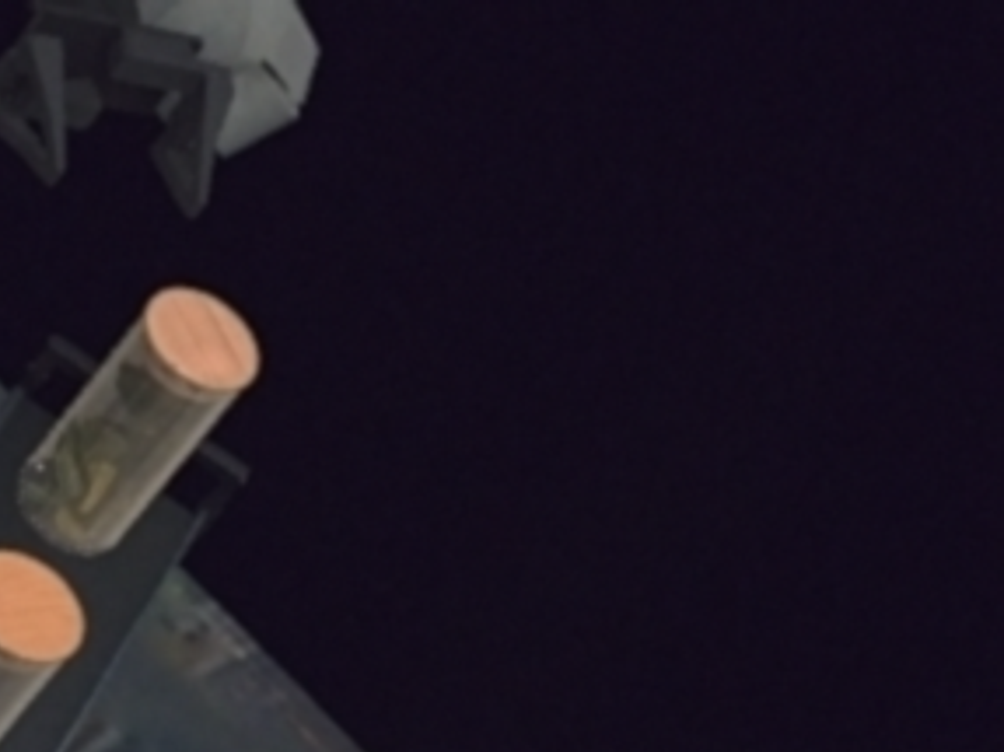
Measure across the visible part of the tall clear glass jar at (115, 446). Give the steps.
Real size ≈ 6.4 cm
Edge pixels: (70, 410), (161, 482)
Apparent size = √((161 - 70)² + (482 - 410)²) = 116 px
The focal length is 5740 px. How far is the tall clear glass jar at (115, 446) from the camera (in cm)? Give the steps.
Depth = focal length × real size / apparent size = 5740 × 6.4 / 116 = 316.7 cm
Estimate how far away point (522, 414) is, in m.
4.423
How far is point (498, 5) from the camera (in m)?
4.290
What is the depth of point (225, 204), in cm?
451.7
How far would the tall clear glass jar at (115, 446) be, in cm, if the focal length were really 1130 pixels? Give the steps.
Depth = focal length × real size / apparent size = 1130 × 6.4 / 116 = 62.3 cm
